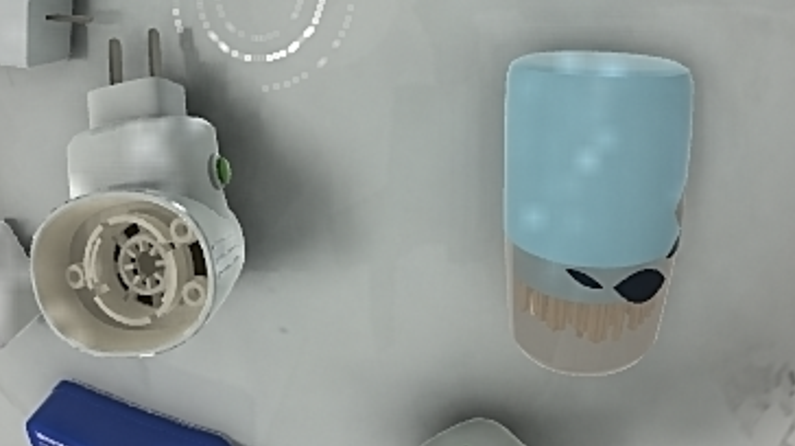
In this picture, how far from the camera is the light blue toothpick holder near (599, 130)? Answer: ~10.5 cm.
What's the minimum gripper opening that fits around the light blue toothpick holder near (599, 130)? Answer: ~4.1 cm.
